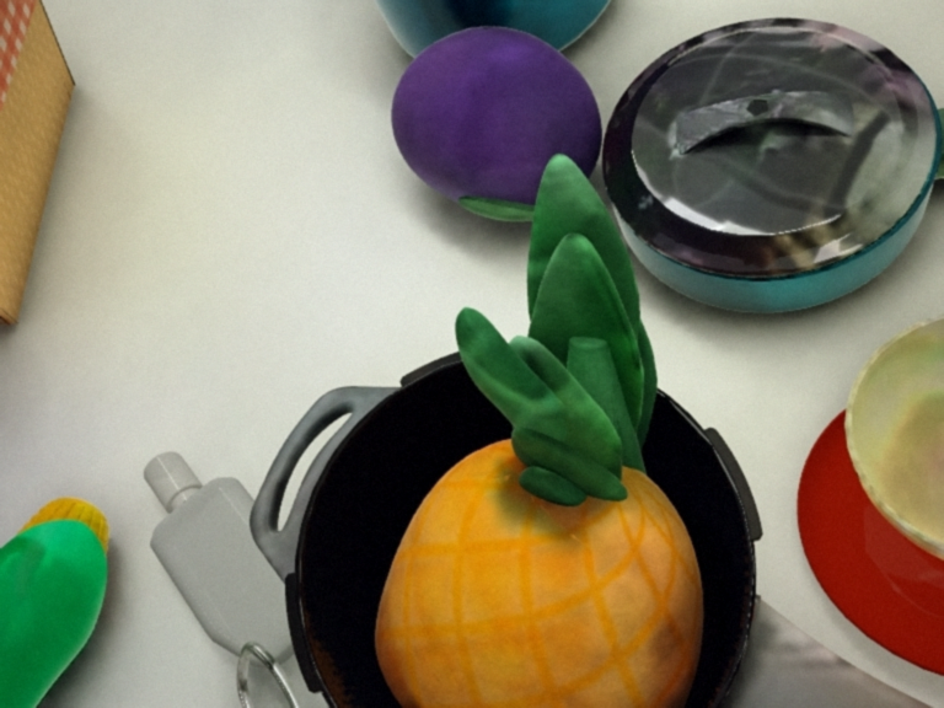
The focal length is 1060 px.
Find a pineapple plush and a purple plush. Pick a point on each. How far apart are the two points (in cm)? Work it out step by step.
Pineapple plush: at (563, 591), depth ~ 23.3 cm
Purple plush: at (465, 141), depth ~ 37.8 cm
Gap in the image plane ~ 13.0 cm
Depth gap = 37.8 - 23.3 = 14.5 cm
Total distance = sqrt(gap in the image plane**2 + depth gap**2) = sqrt(13.0**2 + 14.5**2) = 19.5 cm
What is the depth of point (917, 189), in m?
0.340
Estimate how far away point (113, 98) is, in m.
0.518
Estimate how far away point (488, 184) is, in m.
0.383
